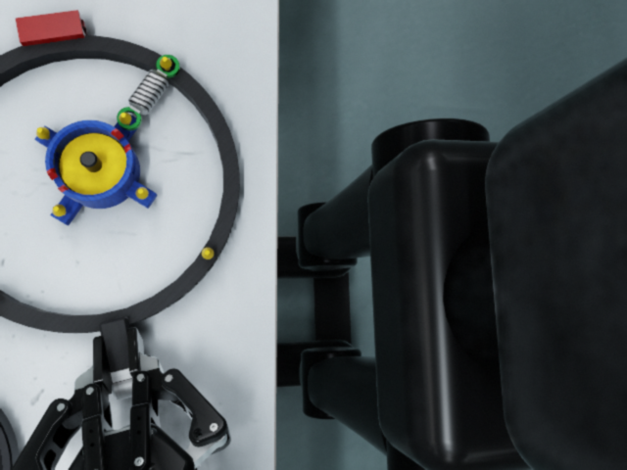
The distance between the lens and the ring near <122, 320> is 38 cm.
Of the spot at <249, 445> and the spot at <622, 271>, the more distant from the viewpoint is the spot at <249, 445>.
The housing near <51, 141> and the spring near <149, 83> sit about 8 cm from each other.
Of the two, the spring near <149, 83> and the spot at <524, 153>, the farther is the spring near <149, 83>.
Along the camera's viewing axis, the housing near <51, 141> is 37 cm out.
